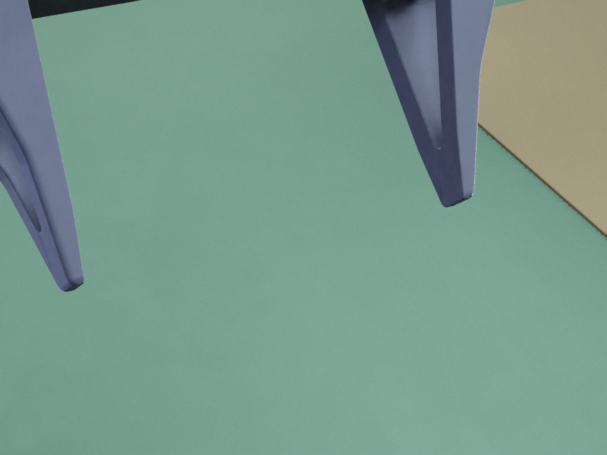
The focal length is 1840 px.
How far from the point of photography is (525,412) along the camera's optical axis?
183.8cm

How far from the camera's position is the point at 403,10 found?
496mm

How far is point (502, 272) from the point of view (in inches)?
80.68

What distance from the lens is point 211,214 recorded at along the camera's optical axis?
2149 millimetres

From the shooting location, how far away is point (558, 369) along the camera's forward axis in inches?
74.69

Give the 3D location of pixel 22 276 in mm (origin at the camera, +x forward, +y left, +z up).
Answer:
(2037, 311, -55)

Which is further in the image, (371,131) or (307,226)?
(371,131)

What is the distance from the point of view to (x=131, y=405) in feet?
6.05

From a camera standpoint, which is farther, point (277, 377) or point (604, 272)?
point (604, 272)

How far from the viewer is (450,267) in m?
2.06

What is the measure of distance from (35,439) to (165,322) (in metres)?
0.23

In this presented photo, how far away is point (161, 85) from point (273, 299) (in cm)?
51.4

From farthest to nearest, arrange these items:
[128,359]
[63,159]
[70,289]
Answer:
[63,159] → [128,359] → [70,289]

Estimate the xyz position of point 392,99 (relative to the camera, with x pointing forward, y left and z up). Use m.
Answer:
(2.387, -0.116, 0.166)

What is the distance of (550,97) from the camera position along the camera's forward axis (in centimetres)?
238.1

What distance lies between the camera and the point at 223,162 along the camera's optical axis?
2.25 m

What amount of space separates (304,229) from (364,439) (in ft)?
1.27

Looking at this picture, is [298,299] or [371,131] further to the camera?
[371,131]

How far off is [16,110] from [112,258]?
5.442ft

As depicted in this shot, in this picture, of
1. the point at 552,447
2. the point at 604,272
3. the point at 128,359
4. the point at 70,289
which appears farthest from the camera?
the point at 604,272

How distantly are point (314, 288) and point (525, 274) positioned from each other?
236 millimetres

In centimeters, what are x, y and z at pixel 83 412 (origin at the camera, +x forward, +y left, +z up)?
(183.4, 21.9, -18.5)

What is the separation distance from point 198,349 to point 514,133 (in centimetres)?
58.4
